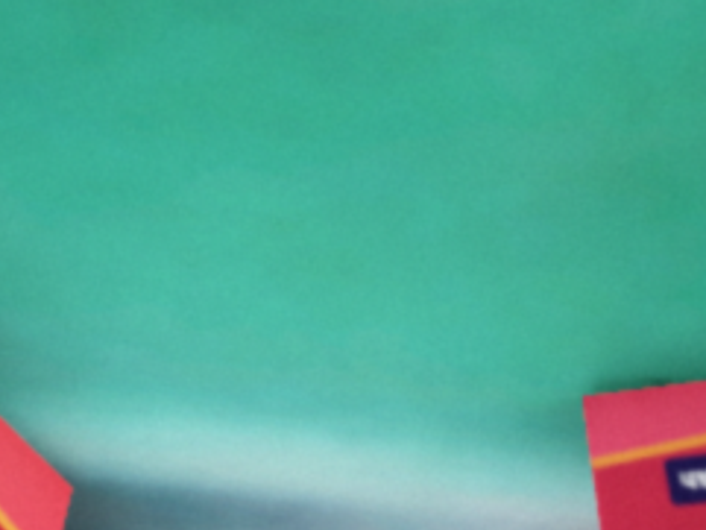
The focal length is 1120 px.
Distance of pixel (622, 42) from the lens?

The picture puts pixel (622, 42) at a depth of 8.6 inches.

Compare the depth of pixel (212, 142) and pixel (610, 344). Which is farther?

When pixel (212, 142) and pixel (610, 344) are compared by camera distance, the farther is pixel (610, 344).

What's the range from the camera to pixel (101, 183)?

The range from the camera to pixel (101, 183) is 9.8 inches.

How long would a straight line from pixel (476, 449) to pixel (19, 423) be?

A string stretched from pixel (476, 449) to pixel (19, 423) would measure 5.0 inches.

How far is pixel (622, 42) away from pixel (610, 344)?

The distance of pixel (622, 42) from pixel (610, 344) is about 3.5 inches.

what is distance between pixel (101, 183) and pixel (212, 142)

The direct distance between pixel (101, 183) and pixel (212, 142) works out to 1.1 inches.

Is pixel (476, 449) less than 5 inches away from where the picture was taken?

No.

